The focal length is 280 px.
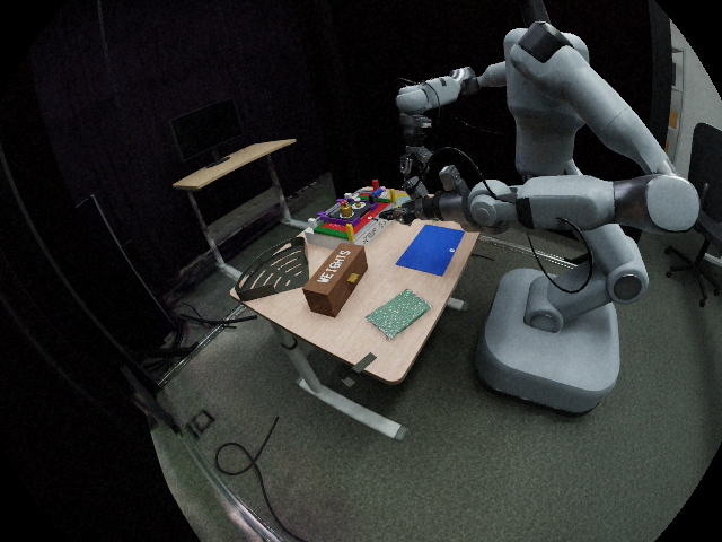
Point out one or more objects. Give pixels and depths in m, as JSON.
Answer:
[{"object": "slotted corner shelf tray", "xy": [265, 291], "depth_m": 0.741}, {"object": "tester", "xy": [319, 237], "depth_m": 0.877}, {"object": "case", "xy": [331, 295], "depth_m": 0.613}, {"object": "blue panel", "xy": [428, 246], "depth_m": 0.805}]

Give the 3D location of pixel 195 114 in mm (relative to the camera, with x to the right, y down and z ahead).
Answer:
(-1144, -1082, 1449)

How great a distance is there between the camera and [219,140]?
167.6 cm

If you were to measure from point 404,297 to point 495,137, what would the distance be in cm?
142.5

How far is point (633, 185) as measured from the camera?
0.251 meters

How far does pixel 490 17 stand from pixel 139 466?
2.587 meters

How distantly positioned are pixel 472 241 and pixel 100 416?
1.405 metres

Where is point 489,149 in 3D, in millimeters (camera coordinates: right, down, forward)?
(835, -791, 1541)

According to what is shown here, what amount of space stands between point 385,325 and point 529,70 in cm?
59.0

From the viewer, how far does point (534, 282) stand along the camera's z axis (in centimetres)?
92.0

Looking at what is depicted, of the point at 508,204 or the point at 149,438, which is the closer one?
the point at 508,204

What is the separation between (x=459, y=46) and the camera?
115.4 cm

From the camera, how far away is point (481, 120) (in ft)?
4.711

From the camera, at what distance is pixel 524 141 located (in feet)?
1.765

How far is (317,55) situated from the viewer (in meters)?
1.559

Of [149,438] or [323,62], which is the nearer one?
[149,438]

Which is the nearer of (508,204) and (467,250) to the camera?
(508,204)

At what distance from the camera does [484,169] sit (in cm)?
166.2
